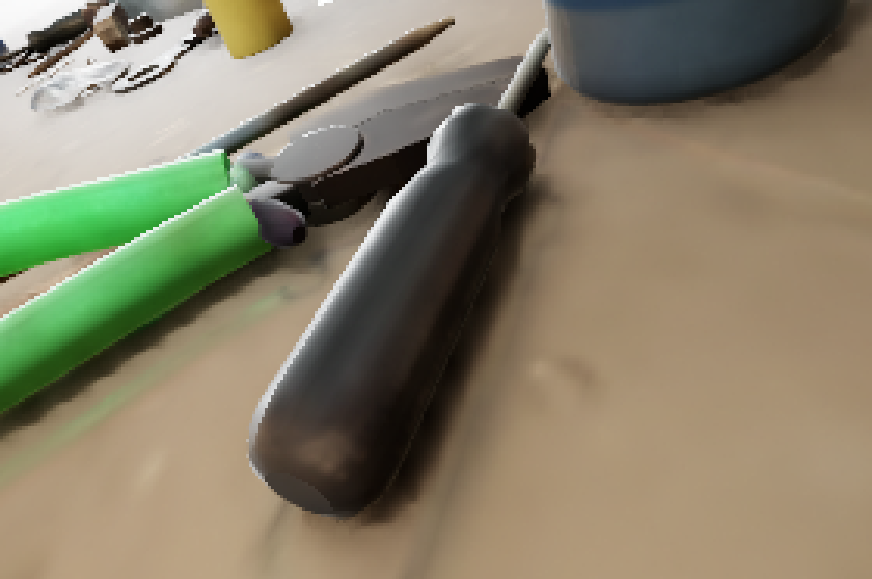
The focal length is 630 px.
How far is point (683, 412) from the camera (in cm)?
8.7
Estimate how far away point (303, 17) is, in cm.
34.9
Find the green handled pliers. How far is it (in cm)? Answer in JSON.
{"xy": [157, 235], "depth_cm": 14.3}
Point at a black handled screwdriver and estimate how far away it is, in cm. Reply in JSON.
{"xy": [478, 157], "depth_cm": 12.3}
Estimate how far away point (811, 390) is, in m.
0.083
